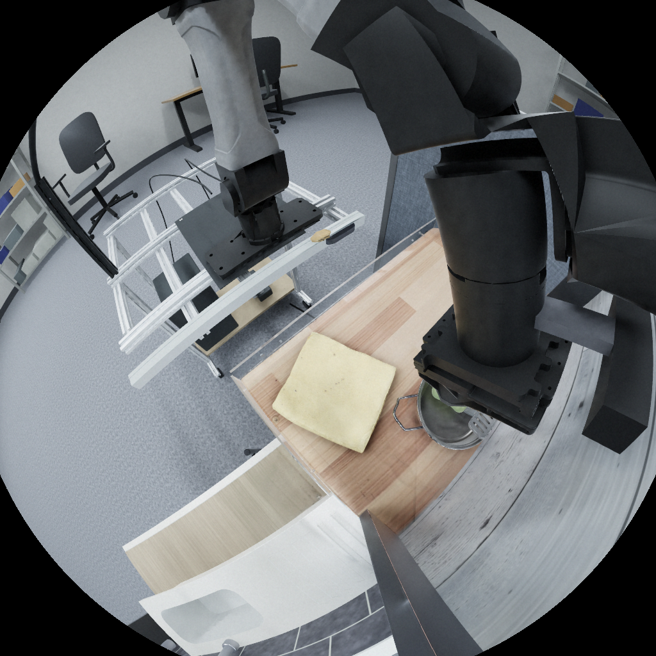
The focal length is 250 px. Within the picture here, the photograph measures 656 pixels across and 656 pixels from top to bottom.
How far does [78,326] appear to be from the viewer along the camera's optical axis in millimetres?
1037

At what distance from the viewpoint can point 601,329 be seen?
65 millimetres

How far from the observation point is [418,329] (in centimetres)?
28.8

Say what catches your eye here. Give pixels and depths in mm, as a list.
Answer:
- yellow towel (323, 390): 253 mm

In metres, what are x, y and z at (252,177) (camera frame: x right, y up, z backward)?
(-0.087, 0.172, -0.238)

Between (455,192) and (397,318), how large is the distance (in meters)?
0.227

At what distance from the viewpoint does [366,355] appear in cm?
26.4

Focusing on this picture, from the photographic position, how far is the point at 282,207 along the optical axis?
0.391 m

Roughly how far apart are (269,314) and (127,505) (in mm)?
1100

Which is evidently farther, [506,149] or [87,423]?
[87,423]

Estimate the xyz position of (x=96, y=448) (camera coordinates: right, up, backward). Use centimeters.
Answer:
(-112.5, -58.4, -72.1)

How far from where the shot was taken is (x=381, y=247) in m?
0.591

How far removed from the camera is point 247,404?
0.838 meters

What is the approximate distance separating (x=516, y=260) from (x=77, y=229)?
0.563m

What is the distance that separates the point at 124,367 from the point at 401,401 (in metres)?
1.260

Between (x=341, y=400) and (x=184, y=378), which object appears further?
(x=184, y=378)

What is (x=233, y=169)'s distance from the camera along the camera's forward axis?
0.216 metres

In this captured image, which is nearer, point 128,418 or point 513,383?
point 513,383
